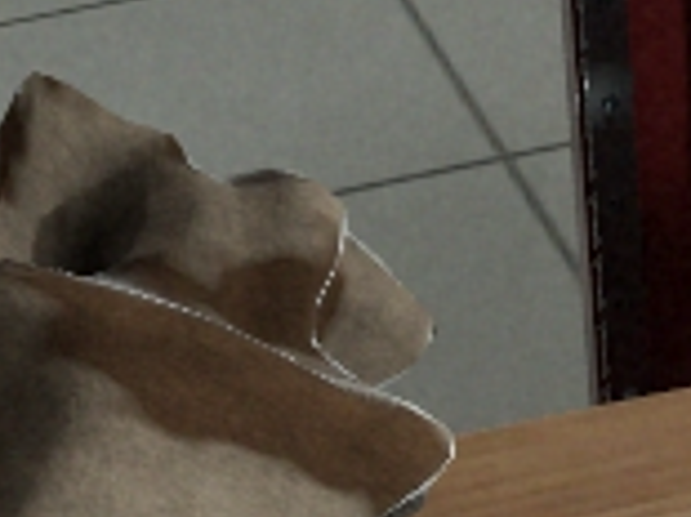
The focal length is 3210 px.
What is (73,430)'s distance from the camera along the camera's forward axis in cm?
42.4

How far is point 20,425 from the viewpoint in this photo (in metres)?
0.428

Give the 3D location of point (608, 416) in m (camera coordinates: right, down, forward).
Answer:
(0.047, 0.029, 0.577)

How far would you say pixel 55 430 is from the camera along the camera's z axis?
42.5cm

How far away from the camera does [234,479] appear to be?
43.0cm

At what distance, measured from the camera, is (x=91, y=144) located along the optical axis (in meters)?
0.466

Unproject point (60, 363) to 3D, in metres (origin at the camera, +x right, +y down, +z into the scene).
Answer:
(-0.038, 0.014, 0.424)

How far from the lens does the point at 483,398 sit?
78.11 inches

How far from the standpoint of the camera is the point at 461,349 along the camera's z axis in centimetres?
203.3

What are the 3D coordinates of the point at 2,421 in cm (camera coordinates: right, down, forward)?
(-4.6, 2.2, 43.0)

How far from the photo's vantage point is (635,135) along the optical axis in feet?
3.616

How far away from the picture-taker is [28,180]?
18.29 inches
